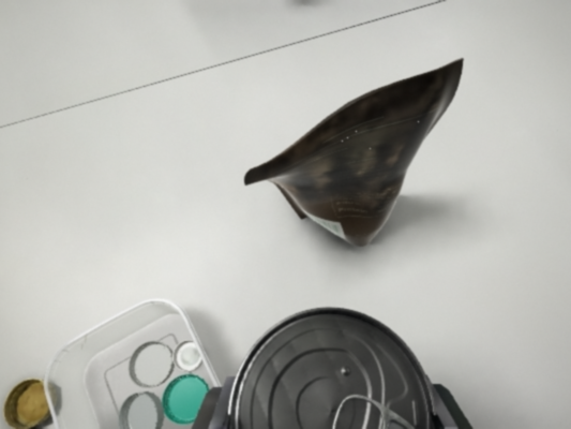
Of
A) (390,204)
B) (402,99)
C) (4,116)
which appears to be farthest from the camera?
(4,116)

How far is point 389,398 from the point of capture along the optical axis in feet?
0.460

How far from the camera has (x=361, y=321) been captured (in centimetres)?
15.2

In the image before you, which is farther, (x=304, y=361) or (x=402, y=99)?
(x=402, y=99)

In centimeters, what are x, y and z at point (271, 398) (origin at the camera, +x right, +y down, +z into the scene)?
(-0.5, 6.9, 14.3)

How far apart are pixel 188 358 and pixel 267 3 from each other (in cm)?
48.7

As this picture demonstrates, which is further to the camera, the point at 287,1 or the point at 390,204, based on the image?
the point at 287,1

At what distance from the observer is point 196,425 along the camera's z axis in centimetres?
13.7

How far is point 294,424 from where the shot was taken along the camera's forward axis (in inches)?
5.47

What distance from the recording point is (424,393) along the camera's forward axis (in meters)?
0.140

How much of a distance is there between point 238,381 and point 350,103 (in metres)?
0.172

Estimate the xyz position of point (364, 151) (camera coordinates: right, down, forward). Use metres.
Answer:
(0.057, -0.045, 0.270)

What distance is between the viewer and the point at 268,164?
0.802 ft

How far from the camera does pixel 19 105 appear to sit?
49.3 cm

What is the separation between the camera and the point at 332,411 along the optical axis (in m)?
0.140

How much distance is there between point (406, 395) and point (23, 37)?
25.53 inches
